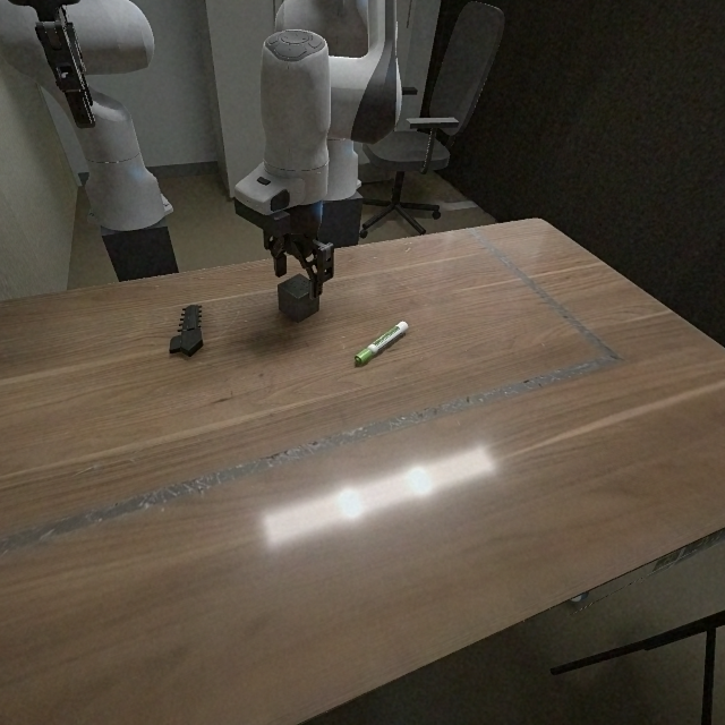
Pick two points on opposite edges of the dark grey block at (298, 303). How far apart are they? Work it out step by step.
Real span ≈ 7.7 cm
Edges: (285, 279), (307, 318)
Span in pixels = √((307 − 285)² + (318 − 279)²) = 45 px
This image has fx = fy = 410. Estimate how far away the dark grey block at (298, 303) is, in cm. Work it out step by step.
Depth = focal length × real span / span in pixels = 410 × 7.7 / 45 = 70.2 cm
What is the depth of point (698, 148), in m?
1.668
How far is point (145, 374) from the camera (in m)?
0.638
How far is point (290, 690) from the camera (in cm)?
38.3
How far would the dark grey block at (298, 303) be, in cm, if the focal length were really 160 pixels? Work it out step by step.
Depth = focal length × real span / span in pixels = 160 × 7.7 / 45 = 27.4 cm
